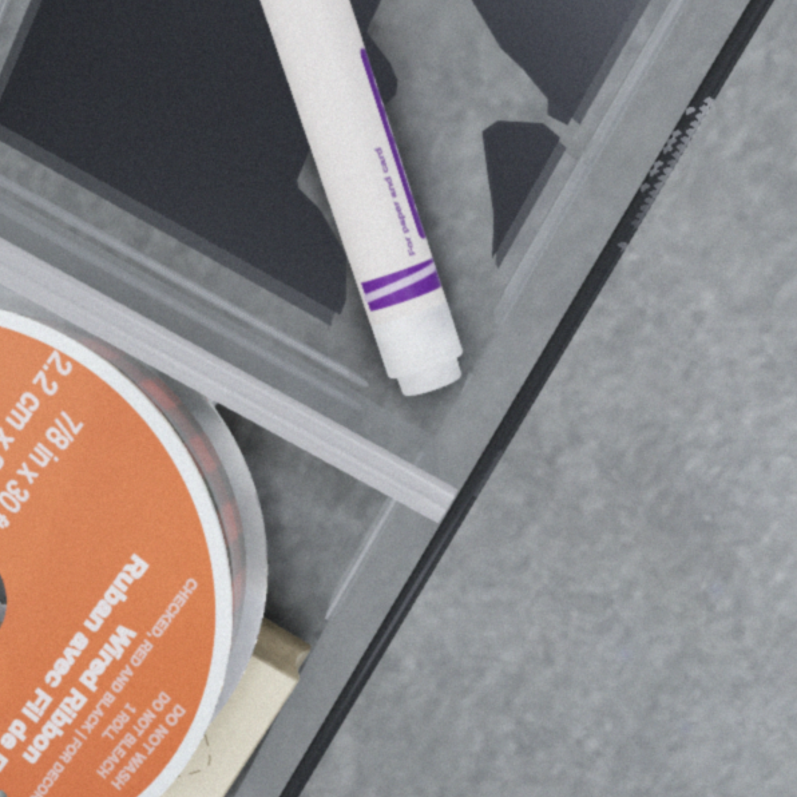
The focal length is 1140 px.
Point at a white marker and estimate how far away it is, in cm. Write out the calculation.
Location: (376, 240)
Edges: (326, 195), (403, 169)
Apparent size = sqrt((403 - 326)^2 + (195 - 169)^2) = 81 px
Physical size: about 1.5 cm
Depth = focal length * physical size / apparent size = 1140 * 1.5 / 81 = 21.1 cm
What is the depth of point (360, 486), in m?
0.24
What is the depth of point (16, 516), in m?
0.19
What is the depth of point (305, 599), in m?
0.24
